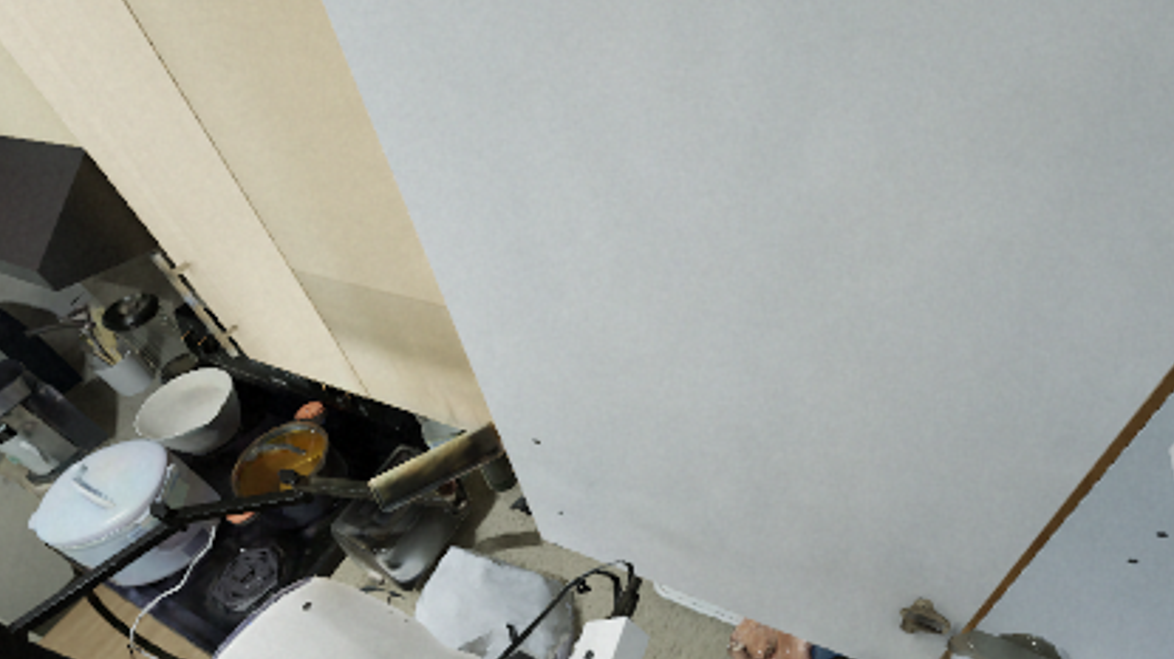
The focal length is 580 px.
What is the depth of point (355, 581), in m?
1.34
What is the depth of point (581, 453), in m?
0.53
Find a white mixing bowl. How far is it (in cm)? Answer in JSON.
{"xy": [179, 408], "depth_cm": 167.1}
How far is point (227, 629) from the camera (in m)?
1.26
